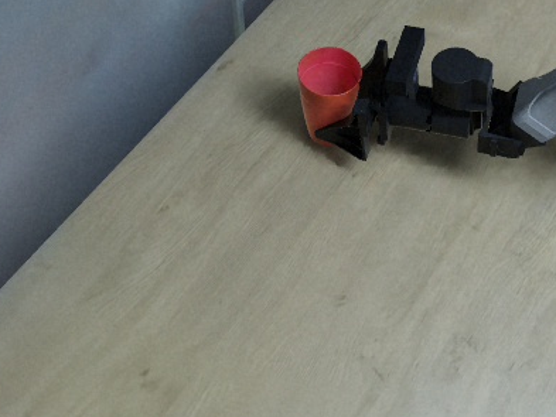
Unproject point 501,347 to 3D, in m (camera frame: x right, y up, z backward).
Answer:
(0.272, -0.169, -1.047)

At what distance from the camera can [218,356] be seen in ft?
3.453

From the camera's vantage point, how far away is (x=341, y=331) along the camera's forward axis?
3.491ft

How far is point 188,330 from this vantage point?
1.071 meters

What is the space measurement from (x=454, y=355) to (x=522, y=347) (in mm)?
85

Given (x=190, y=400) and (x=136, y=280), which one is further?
(x=136, y=280)

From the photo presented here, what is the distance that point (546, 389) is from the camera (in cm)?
101.9

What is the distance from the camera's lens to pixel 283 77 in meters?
1.266

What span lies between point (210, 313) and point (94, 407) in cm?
17.0

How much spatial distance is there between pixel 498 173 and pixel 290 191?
286 mm

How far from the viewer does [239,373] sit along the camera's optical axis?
1041 mm

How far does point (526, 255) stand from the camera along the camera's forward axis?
3.642 ft

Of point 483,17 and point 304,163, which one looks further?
point 483,17

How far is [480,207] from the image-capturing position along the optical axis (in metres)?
1.148

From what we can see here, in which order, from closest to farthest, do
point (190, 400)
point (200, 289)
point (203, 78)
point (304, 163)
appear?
point (190, 400)
point (200, 289)
point (304, 163)
point (203, 78)

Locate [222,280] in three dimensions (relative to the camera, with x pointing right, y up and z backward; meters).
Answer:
(-0.068, -0.090, -1.103)

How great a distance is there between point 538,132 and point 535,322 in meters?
0.238
